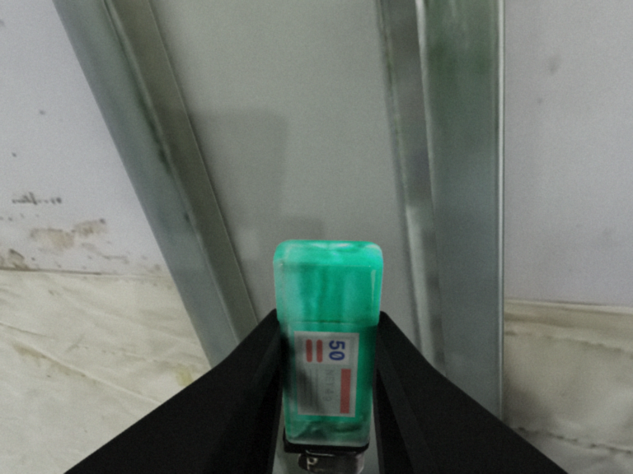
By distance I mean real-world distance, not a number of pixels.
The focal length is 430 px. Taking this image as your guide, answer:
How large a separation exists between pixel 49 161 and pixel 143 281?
2.74 inches

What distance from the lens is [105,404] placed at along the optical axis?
0.946ft

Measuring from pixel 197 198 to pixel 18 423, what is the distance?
307mm

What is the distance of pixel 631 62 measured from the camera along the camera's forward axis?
118 mm

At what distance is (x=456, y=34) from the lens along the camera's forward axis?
0.106 m

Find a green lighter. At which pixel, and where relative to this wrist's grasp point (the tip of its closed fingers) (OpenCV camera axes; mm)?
(331, 403), offset (1, 20, -2)

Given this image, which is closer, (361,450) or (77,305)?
(361,450)

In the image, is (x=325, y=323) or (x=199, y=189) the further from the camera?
(x=199, y=189)

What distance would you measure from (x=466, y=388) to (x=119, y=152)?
155 mm

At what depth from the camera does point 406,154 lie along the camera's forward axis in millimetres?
145

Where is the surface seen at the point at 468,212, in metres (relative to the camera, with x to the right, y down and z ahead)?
(0.046, -0.007, 0.129)

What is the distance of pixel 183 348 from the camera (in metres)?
0.236

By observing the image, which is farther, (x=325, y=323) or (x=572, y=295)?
(x=572, y=295)

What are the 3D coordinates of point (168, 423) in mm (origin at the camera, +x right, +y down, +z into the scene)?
(-21, 27, 62)

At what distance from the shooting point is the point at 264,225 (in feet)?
0.578

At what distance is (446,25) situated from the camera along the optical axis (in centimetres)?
10.6

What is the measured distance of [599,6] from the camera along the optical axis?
11.4cm

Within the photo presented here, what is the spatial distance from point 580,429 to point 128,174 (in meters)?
0.216
